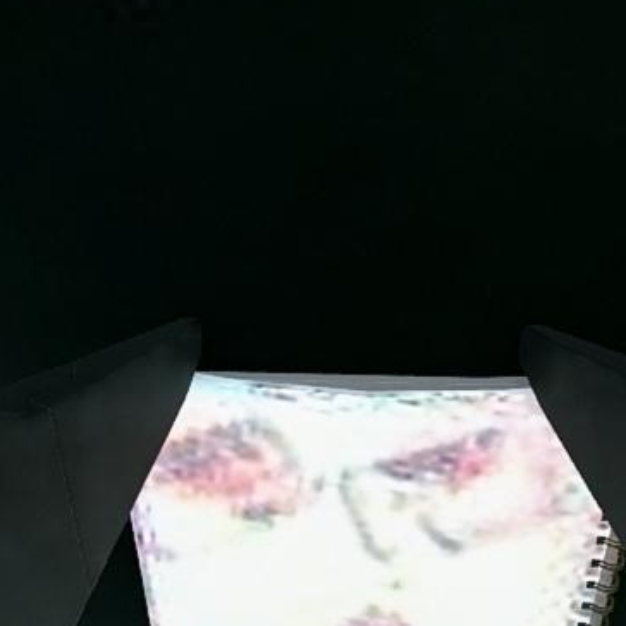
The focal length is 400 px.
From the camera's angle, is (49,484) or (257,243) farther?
(257,243)

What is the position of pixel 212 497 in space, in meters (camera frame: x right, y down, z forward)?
(-0.030, 0.053, 0.132)

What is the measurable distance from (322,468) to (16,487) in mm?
80

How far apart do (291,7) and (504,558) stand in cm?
16.2

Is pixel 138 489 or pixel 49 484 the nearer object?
pixel 49 484

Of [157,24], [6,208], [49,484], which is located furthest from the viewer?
[6,208]

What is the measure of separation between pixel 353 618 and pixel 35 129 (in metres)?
0.174

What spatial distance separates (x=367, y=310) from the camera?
0.365 feet

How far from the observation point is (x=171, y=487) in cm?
13.2

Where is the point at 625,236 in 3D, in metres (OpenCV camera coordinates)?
(0.079, -0.021, 0.097)

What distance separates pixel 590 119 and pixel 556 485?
0.322ft

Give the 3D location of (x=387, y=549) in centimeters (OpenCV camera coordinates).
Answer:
(2.3, 6.9, 13.4)

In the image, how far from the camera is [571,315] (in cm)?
10.7

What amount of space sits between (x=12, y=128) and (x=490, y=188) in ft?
0.401

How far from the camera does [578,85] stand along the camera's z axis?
83 millimetres

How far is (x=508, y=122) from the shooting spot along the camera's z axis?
0.289 ft

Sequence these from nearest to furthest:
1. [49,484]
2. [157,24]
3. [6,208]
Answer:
[49,484], [157,24], [6,208]

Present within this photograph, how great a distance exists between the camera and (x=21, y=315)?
0.399 ft

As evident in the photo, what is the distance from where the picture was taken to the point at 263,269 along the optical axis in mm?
109

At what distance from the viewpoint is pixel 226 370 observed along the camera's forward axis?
123 millimetres

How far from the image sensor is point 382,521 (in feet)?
0.427

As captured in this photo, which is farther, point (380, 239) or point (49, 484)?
point (380, 239)

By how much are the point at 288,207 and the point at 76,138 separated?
0.185ft
